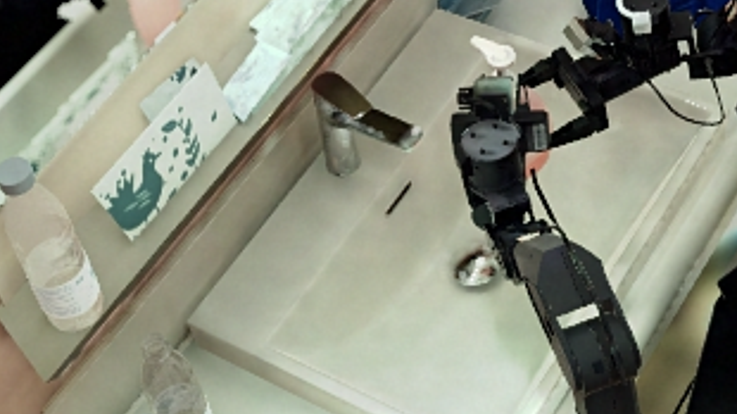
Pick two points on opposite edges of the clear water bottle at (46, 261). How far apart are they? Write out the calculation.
Physical size: about 5.7 cm
Endpoints: (26, 271), (80, 245)
Size in the image = sqrt((80 - 26)^2 + (271 - 245)^2) = 60 px
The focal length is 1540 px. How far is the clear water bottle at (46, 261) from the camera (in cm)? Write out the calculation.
Depth = focal length * physical size / size in the image = 1540 * 5.7 / 60 = 146.3 cm
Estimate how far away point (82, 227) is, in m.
1.637
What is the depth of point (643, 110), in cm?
199.0
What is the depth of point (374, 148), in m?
1.985
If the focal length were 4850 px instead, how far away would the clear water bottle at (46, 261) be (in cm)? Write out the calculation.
Depth = focal length * physical size / size in the image = 4850 * 5.7 / 60 = 460.8 cm
